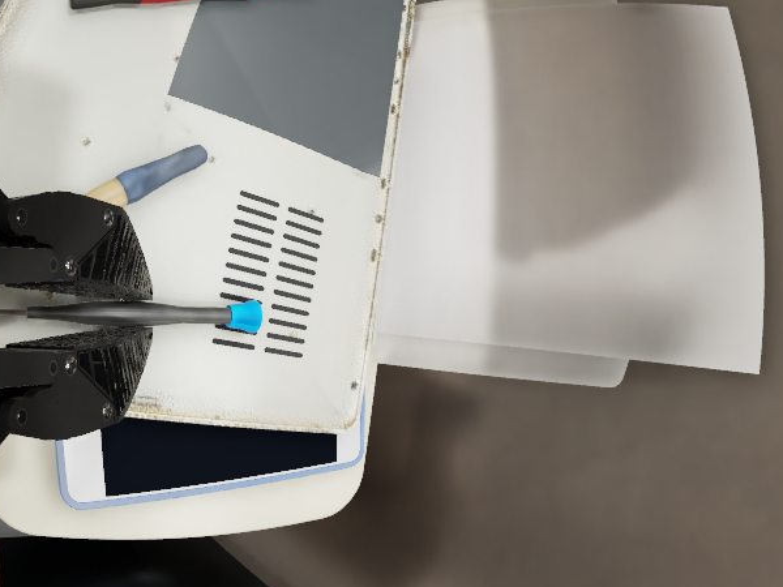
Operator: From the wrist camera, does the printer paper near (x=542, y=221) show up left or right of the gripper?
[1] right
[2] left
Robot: [1]
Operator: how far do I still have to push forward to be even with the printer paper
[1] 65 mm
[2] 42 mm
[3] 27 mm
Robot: [1]
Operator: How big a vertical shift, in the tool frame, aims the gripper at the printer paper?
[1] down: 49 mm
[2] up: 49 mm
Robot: [2]
